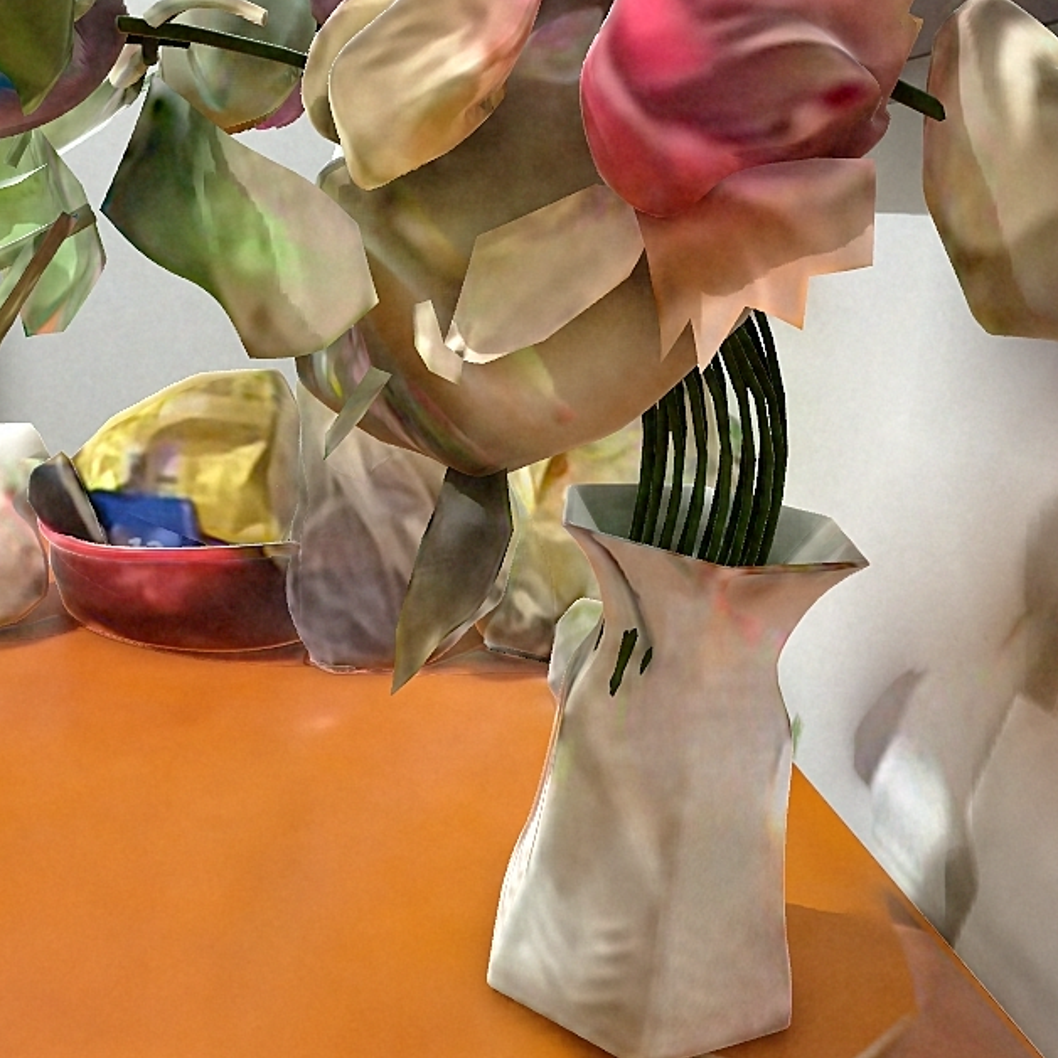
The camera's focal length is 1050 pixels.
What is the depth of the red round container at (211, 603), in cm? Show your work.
Physical size ≈ 13.2 cm
Edges: (55, 578), (286, 600)
Apparent size = √((286 - 55)² + (600 - 578)²) = 232 px
Depth = focal length · physical size / apparent size = 1050 · 13.2 / 232 = 59.7 cm
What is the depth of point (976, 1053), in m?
0.357
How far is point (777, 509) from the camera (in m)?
0.323
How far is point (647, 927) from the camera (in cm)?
32.8
